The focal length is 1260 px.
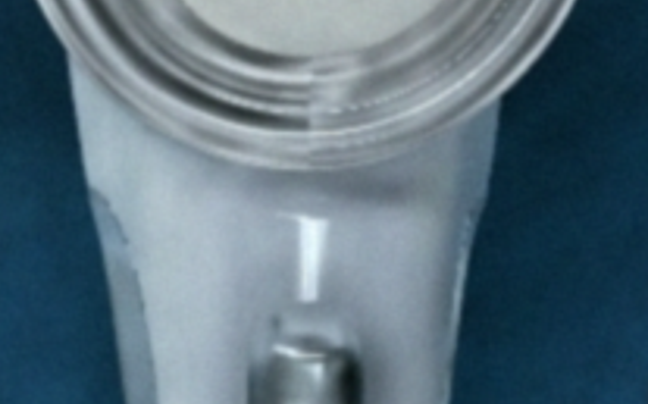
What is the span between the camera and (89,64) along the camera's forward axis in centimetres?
11.5

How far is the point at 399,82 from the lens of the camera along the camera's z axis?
4.55 inches

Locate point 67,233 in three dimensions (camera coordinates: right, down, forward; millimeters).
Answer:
(-45, 6, 220)

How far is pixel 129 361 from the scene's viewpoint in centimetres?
19.2

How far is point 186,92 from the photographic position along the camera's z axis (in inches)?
4.52

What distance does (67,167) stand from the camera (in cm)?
21.7

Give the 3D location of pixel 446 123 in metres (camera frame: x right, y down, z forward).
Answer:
(0.011, -0.007, 0.118)

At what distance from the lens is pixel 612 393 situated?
0.234 meters

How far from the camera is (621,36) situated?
21.7 cm

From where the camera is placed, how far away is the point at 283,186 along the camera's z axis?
12.9 cm

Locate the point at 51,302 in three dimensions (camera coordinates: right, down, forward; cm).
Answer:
(-4.8, 1.8, 22.3)

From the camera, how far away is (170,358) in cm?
14.2
